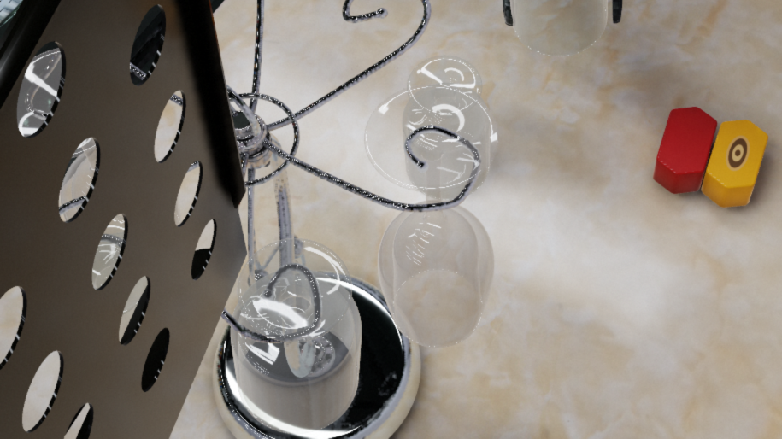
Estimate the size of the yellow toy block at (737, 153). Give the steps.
Actual size ~ 7.2 cm
Edges: (721, 206), (748, 120)
Apparent size = sqrt((748 - 721)**2 + (206 - 120)**2) = 90 px
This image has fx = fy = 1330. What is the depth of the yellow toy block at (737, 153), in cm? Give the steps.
Distance from the camera = focal length * actual size / apparent size = 1330 * 7.2 / 90 = 106.4 cm
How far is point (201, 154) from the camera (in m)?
0.44
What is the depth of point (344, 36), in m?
1.15
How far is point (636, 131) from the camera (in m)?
1.09
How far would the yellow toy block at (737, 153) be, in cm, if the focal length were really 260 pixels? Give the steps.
Distance from the camera = focal length * actual size / apparent size = 260 * 7.2 / 90 = 20.8 cm
